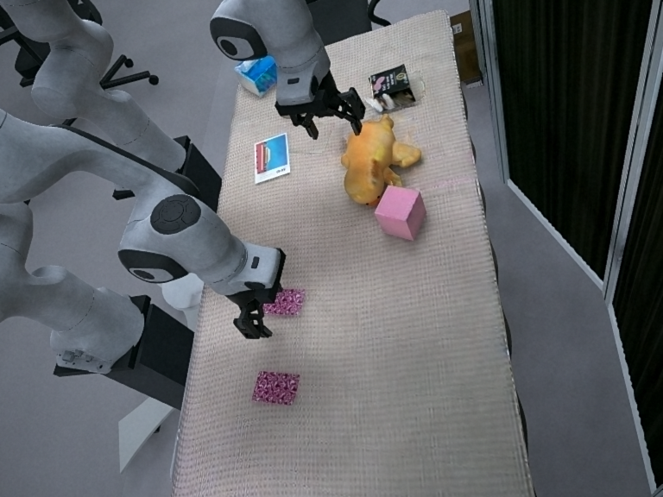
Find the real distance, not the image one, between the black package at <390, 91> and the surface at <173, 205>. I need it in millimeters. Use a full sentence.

Taking depth into account, the black package at <390, 91> and the surface at <173, 205> are 675 millimetres apart.

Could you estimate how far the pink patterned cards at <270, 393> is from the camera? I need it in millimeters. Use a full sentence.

The pink patterned cards at <270, 393> lie at roughly 949 millimetres from the camera.

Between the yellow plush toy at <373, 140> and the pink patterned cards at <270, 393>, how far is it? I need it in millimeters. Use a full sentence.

A straight line from the pink patterned cards at <270, 393> to the yellow plush toy at <373, 140> would be 549 millimetres long.

